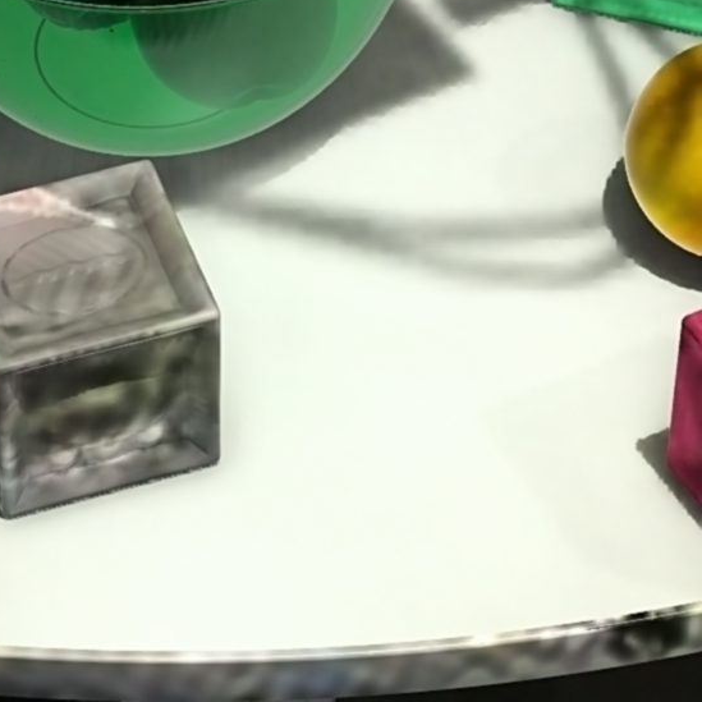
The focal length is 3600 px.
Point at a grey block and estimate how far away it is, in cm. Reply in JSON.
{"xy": [60, 408], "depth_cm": 83.3}
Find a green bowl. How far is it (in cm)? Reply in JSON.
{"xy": [14, 42], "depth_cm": 86.5}
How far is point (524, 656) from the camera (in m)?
0.83
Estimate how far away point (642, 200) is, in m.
0.89
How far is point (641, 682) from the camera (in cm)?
173.0
